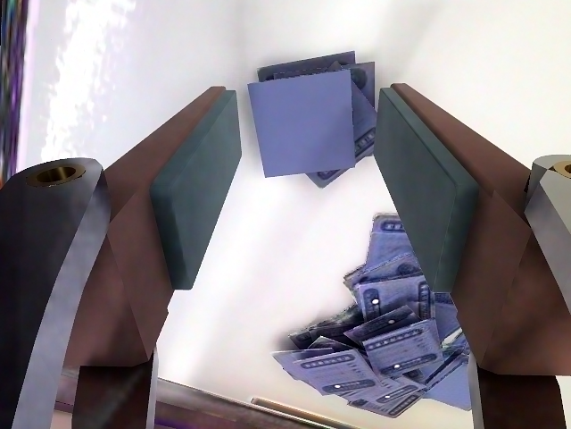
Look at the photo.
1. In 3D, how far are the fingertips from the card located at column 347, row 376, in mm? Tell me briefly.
Roughly 126mm.
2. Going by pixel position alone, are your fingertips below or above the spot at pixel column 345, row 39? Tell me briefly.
In the camera image, the fingertips are below the spot at pixel column 345, row 39.
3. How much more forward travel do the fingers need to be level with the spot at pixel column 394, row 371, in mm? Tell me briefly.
Roughly 8mm ahead of the tips.
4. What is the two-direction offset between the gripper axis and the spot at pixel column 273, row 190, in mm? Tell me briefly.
12mm left and 35mm down, roughly.
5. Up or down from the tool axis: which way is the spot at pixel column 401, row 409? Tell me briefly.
The gripper should go down.
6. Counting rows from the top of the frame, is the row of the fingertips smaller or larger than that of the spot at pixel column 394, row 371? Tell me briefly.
The row number is smaller for the fingertips.
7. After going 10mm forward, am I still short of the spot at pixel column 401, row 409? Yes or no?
Yes
